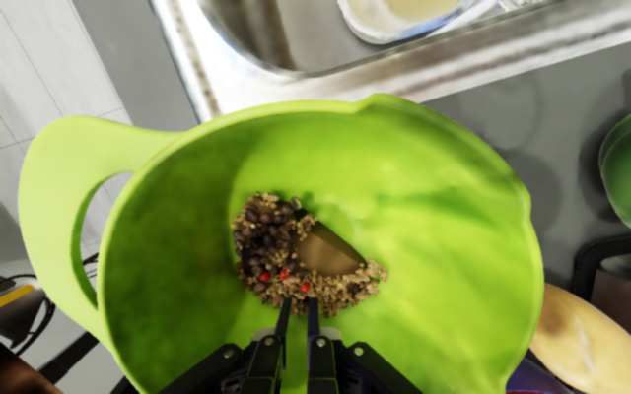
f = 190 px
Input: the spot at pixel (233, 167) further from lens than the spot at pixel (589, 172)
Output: nope
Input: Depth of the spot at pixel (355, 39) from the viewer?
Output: 9.5 in
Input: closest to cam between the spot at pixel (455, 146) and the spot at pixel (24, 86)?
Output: the spot at pixel (455, 146)
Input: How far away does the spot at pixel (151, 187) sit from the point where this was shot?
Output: 3.1 in
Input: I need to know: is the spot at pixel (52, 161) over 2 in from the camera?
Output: yep
